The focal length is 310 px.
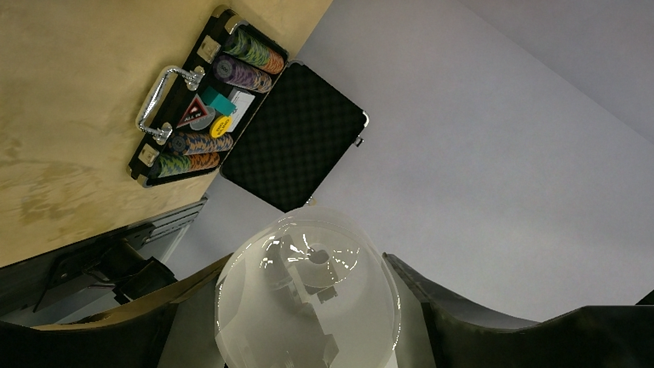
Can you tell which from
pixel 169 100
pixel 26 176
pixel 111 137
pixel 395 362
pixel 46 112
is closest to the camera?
pixel 46 112

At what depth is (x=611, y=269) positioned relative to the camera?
686mm

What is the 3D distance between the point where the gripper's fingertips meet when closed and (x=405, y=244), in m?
0.67

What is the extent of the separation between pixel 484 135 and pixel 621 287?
449mm

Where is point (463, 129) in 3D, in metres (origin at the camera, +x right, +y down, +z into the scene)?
(0.308, -0.124, 0.701)

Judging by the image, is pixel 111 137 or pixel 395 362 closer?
pixel 111 137

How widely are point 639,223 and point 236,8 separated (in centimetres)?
89.0

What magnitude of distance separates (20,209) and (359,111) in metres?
0.57

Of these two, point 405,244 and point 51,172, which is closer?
point 51,172

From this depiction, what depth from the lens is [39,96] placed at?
30.1cm

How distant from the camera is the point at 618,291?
2.262 ft

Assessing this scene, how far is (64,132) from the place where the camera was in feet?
1.15

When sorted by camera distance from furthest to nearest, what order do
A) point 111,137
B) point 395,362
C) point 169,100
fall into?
point 395,362 > point 169,100 > point 111,137

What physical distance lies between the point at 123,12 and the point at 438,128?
24.03 inches

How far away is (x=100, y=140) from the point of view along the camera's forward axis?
15.89 inches

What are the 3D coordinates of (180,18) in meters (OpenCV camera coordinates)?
(-0.177, -0.201, 0.377)

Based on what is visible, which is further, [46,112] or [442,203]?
[442,203]

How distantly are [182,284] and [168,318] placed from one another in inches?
0.76

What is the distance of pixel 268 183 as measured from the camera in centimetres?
71.9

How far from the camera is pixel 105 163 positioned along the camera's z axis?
438 millimetres

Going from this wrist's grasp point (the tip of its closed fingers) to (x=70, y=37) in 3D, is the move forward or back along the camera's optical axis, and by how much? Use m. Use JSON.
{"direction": "forward", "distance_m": 0.145}

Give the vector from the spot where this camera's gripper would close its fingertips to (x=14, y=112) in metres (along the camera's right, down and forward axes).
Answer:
(-0.286, -0.098, 0.149)

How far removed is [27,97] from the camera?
293 mm

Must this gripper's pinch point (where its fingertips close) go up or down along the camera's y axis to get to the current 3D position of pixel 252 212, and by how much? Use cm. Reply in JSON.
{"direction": "down", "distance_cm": 4.7}

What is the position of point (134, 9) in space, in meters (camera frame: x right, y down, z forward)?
(-0.199, -0.180, 0.322)

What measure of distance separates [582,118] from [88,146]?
0.88 metres

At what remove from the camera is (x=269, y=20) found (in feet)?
1.75
